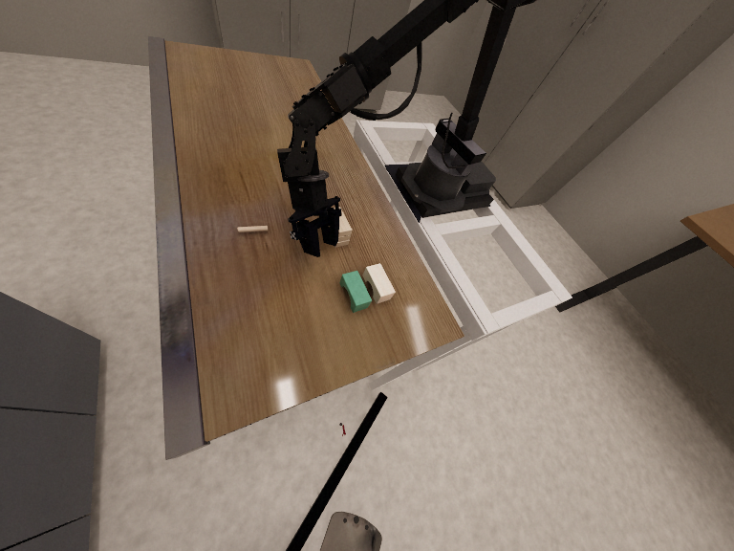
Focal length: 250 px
[request] Is distance camera to the spot at (485, 460) smaller than 2 m? Write 1 for yes and 0 for no.
[reply] 1
[request] Of the spot at (56, 431) and the green arch block at (357, 301), which lies nearer to the camera?
[reply] The green arch block at (357, 301)
[request] Range to the natural wooden arch block at (378, 281) (meters)?
[reply] Around 0.419 m
[request] Identify the one closer to the camera: the spot at (670, 496) or the spot at (312, 28).
[reply] The spot at (670, 496)
[request] what is distance between the natural wooden arch block at (378, 281) and the green arch block at (357, 301)
Report lengths in meters.
[reply] Around 0.054 m
[request] Checking: how far is the spot at (110, 298) from the spot at (312, 28) (meters)?
[reply] Around 1.905 m
[request] Tell me how far into the scene the spot at (110, 298) sits, measured from the camera. Report lengths in meters.
[reply] Around 1.000 m
